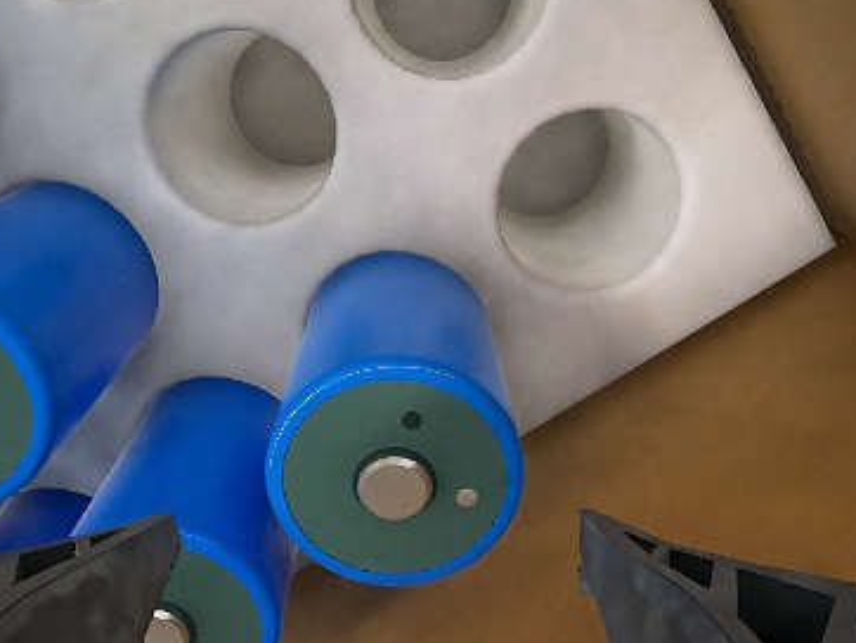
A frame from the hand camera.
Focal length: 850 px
Question: Should the end effector go left or right so it's aligned with the spot at pixel (509,209)?
Answer: right

Question: For a student exercise: find the displacement, in the gripper frame, from the fingertips to the blue cylindrical battery seen at (379,358).
Answer: left: 0.1 cm, up: 2.3 cm, forward: 2.3 cm

Question: how much further forward from fingertips to the spot at pixel (509,209)
Answer: 15.7 cm

